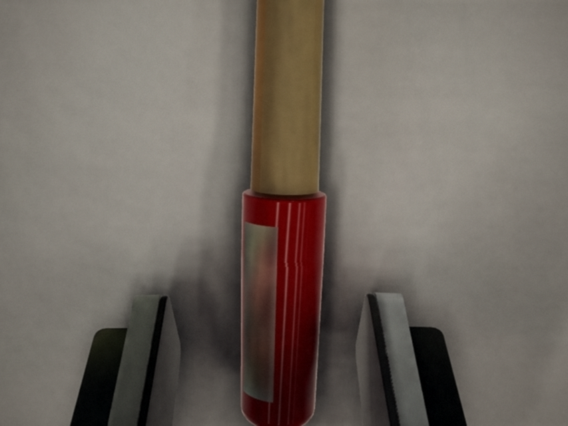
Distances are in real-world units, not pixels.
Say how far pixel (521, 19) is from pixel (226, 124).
6.1 centimetres

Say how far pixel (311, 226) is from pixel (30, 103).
6.2 centimetres

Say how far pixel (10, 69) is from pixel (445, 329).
10.5 centimetres

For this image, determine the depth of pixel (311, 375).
11.3 centimetres

